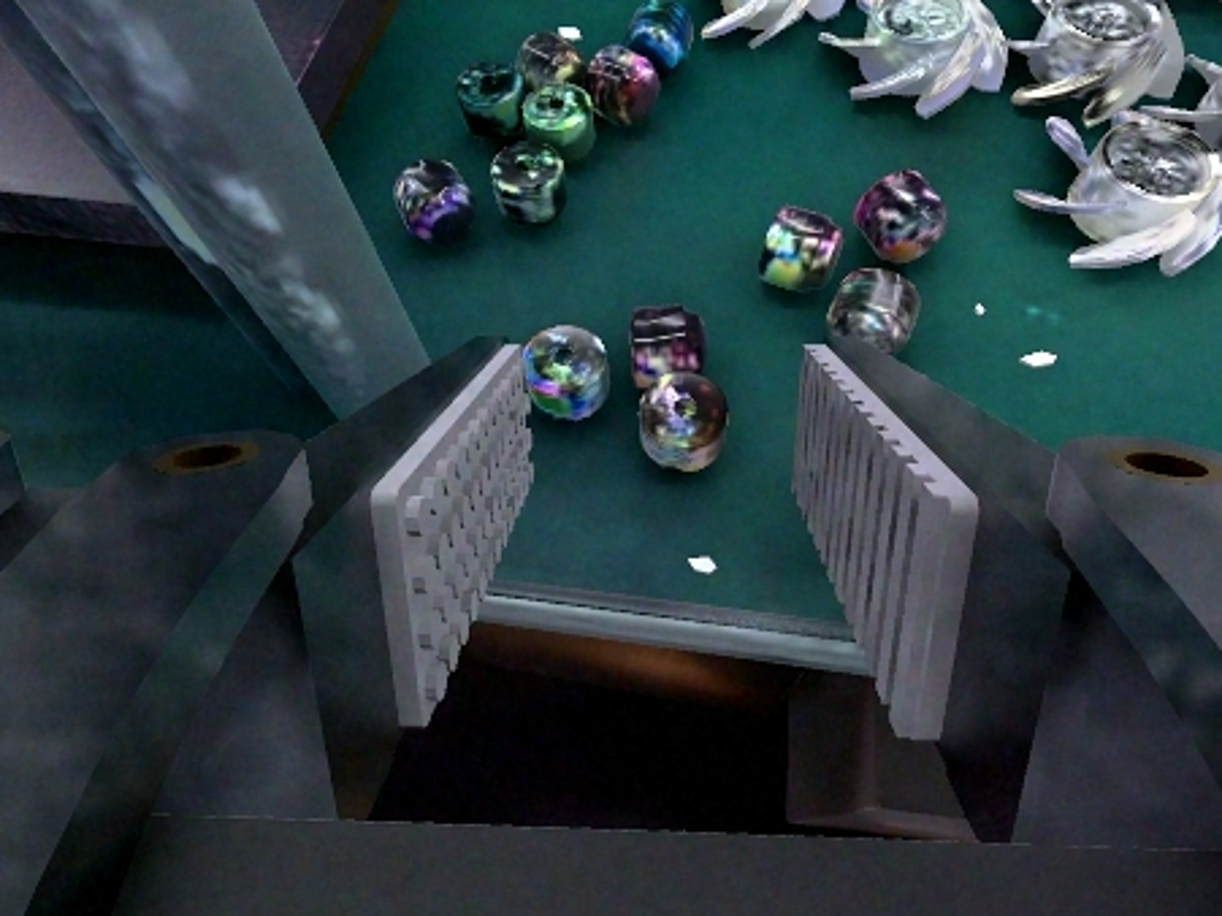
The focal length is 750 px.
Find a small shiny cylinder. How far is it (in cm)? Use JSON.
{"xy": [692, 418], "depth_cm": 15.6}
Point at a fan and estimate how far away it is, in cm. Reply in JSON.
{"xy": [946, 58], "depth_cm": 21.1}
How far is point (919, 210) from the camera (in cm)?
17.9
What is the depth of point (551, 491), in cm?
16.9
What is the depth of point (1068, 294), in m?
0.186
